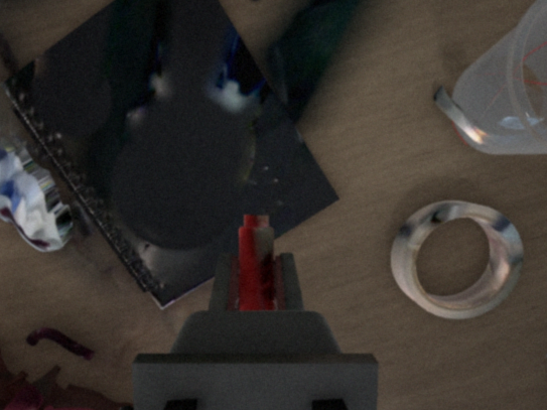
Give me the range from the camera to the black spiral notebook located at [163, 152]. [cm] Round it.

26 cm

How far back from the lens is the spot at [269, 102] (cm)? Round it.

26 cm

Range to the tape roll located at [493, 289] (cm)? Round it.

28 cm

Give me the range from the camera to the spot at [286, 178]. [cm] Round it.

27 cm

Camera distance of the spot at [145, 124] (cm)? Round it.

26 cm

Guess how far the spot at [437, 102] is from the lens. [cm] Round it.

27 cm

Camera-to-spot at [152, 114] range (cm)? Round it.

26 cm

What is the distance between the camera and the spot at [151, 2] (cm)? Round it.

25 cm

